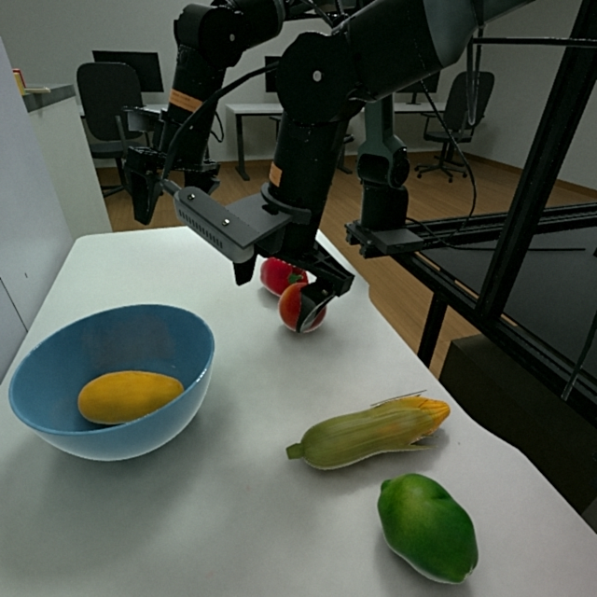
Question: Now determine: the green fruit at pixel (420, 523) or the corn cob at pixel (412, 423), which is farther from the camera?
A) the green fruit B) the corn cob
Answer: B

Question: The blue bowl at pixel (171, 337) vs the point at (292, 455): how much deeper into the scene is the first?
A) 23.7 centimetres B) 11.1 centimetres C) 5.2 centimetres D) 2.4 centimetres
Answer: B

Question: Tell me whether the point at (210, 508) is closer to the camera than the point at (210, 293).
A) Yes B) No
Answer: A

Question: What's the camera's distance to the point at (217, 501)?
A) 35.5 centimetres B) 21.4 centimetres
Answer: A

